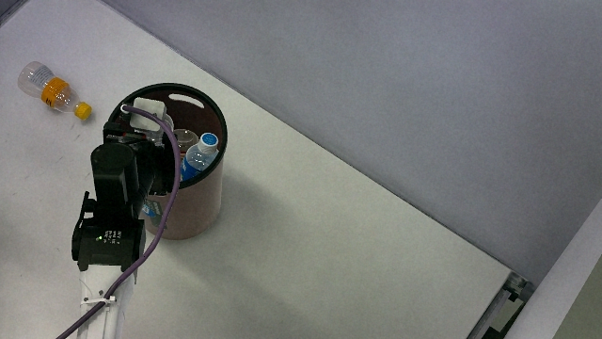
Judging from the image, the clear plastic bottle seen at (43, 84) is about 0.13 metres long.
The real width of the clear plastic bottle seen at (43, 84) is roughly 0.06 metres.
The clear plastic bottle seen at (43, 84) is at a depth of 1.70 metres.
